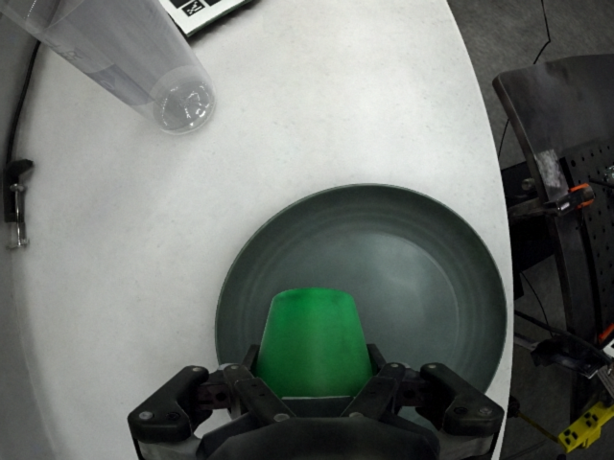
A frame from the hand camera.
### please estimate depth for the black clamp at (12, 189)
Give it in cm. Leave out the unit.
27.4

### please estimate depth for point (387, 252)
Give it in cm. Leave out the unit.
25.9

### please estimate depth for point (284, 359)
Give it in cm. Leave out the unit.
14.5

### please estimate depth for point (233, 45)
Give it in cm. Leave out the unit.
28.7

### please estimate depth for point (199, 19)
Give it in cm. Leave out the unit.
26.7

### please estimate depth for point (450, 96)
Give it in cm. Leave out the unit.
27.1

